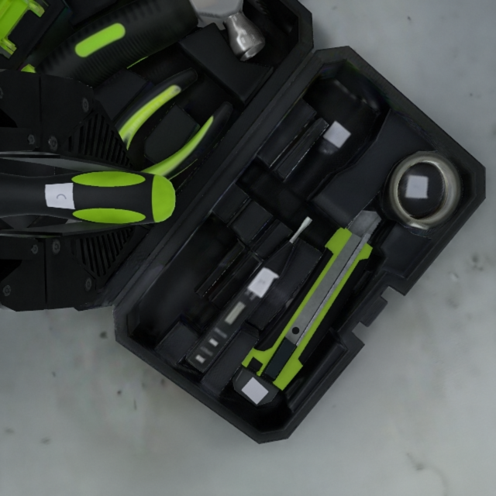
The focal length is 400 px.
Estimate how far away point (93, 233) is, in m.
0.16
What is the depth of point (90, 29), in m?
0.25
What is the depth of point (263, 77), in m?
0.27
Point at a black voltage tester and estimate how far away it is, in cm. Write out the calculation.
Position in the image: (206, 348)
Endpoints: (192, 365), (310, 218)
Size in pixels = sqrt((310 - 192)^2 + (365 - 218)^2) = 189 px
True size: about 13.0 cm
Distance from the camera = focal length * true size / size in pixels = 400 * 13.0 / 189 = 27.5 cm
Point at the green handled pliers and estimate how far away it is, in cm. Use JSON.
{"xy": [147, 101], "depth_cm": 26.5}
